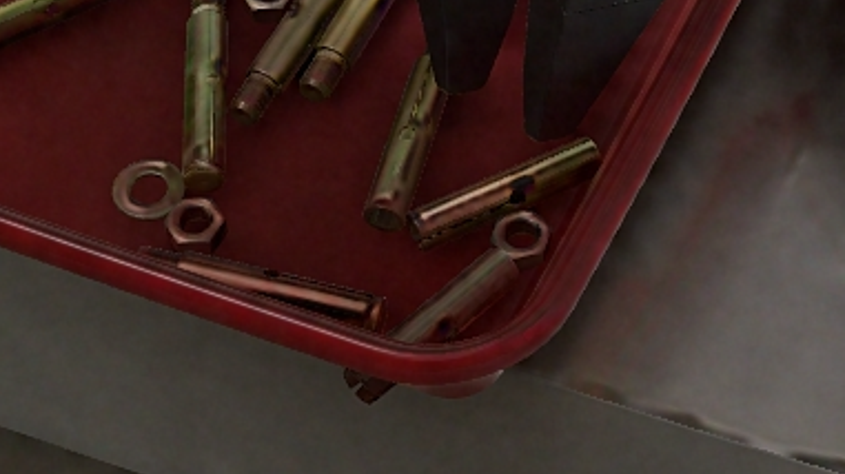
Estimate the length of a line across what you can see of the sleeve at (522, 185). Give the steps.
Physical size ≈ 4.3 cm
Endpoints: (410, 234), (598, 153)
Size in the image = √((598 − 410)² + (234 − 153)²) = 205 px
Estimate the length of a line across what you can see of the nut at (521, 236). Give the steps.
Physical size ≈ 1.3 cm
Endpoints: (499, 217), (545, 256)
Size in the image = √((545 − 499)² + (256 − 217)²) = 60 px
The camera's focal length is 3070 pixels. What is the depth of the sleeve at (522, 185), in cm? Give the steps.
Depth = focal length × physical size / size in the image = 3070 × 4.3 / 205 = 64.4 cm
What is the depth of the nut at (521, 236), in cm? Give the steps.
Depth = focal length × physical size / size in the image = 3070 × 1.3 / 60 = 66.5 cm
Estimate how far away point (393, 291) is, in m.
0.648
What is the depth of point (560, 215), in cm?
65.3
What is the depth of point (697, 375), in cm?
62.9
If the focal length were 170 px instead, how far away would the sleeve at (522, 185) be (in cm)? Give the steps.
Depth = focal length × physical size / size in the image = 170 × 4.3 / 205 = 3.6 cm
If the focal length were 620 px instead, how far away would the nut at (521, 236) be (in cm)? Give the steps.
Depth = focal length × physical size / size in the image = 620 × 1.3 / 60 = 13.4 cm
